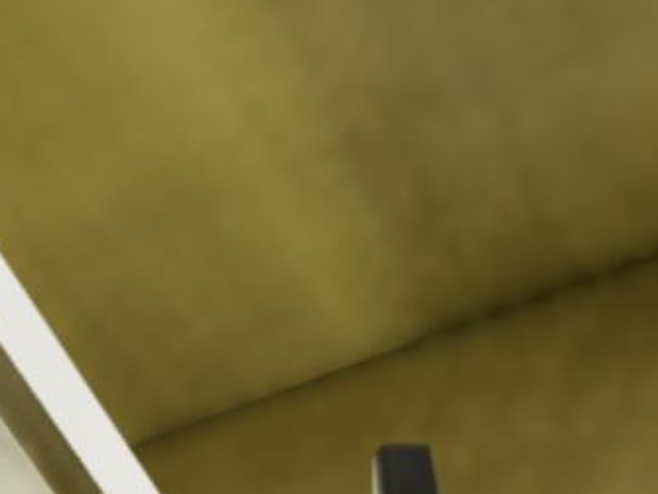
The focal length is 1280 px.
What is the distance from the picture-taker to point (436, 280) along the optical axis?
500mm

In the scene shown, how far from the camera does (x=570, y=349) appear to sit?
1.492ft

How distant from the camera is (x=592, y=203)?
18.86 inches

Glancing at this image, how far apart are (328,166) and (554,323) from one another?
0.104 m

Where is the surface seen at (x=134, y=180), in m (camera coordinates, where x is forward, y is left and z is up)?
(0.493, 0.074, 0.026)

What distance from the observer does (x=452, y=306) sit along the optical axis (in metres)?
0.505

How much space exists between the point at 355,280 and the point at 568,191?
0.090m

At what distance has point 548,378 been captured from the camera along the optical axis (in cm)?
44.5

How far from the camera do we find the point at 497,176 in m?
0.478

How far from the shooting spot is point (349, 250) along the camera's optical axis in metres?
0.498

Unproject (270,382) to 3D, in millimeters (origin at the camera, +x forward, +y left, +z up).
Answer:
(529, 24, -56)

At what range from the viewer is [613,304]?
0.468 meters

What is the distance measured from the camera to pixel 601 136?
467mm

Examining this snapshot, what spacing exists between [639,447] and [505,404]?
65mm

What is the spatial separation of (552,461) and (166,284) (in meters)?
0.183

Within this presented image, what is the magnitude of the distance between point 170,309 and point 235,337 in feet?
0.093

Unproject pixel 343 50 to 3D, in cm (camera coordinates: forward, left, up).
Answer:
(46.2, -0.5, 7.1)
